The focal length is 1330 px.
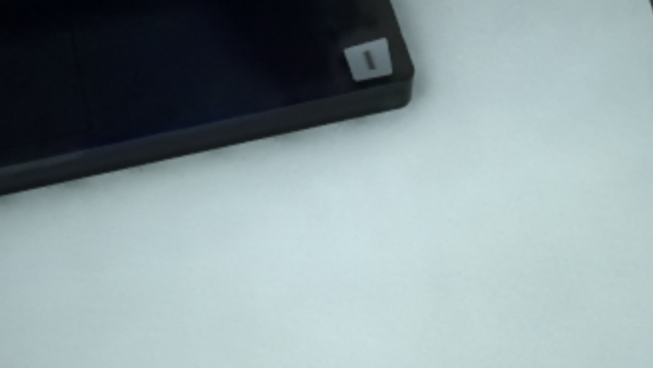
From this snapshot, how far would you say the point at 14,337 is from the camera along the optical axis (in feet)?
1.397

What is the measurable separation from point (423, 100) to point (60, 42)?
0.128m

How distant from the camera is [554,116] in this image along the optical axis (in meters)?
0.467

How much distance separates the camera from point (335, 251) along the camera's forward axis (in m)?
0.441

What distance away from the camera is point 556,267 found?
1.435 ft

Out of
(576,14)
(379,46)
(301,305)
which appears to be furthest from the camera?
(576,14)

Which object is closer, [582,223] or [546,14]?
[582,223]

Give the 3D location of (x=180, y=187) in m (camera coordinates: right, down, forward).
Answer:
(-0.050, 0.001, 0.453)

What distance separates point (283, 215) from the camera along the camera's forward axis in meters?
0.448

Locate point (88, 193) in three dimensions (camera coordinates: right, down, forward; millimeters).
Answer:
(-80, 3, 452)

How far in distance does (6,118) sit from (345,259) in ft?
0.400

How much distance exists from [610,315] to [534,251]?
33 millimetres

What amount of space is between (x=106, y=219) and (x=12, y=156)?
0.037 m

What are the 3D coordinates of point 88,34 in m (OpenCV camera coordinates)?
(-0.082, -0.052, 0.463)

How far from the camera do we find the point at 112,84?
1.484 ft

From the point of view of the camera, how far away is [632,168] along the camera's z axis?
1.498 feet

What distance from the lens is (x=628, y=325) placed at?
1.400ft

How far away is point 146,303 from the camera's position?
0.432 m

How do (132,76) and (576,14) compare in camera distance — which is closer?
(132,76)

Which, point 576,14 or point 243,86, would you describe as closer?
point 243,86

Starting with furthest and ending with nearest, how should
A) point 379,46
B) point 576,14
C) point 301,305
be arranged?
1. point 576,14
2. point 379,46
3. point 301,305

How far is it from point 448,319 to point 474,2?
129mm

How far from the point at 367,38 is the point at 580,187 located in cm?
9.0
